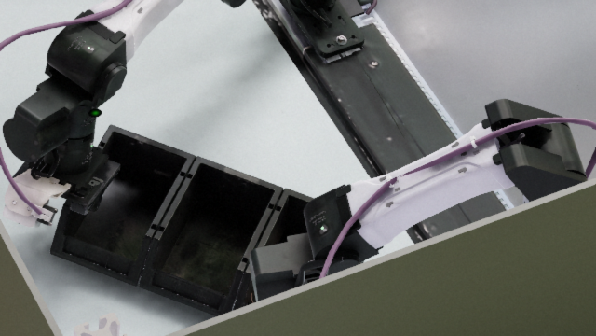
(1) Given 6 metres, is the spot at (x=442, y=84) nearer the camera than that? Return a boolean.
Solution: true
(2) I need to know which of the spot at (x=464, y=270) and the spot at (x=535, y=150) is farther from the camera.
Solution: the spot at (x=535, y=150)
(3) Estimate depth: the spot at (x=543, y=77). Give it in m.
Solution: about 2.67 metres
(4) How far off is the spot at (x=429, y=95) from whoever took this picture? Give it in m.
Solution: about 2.63 metres
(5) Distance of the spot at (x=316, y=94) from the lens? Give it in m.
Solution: about 2.63 metres
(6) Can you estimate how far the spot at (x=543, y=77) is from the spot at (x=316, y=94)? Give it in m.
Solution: about 0.32 metres
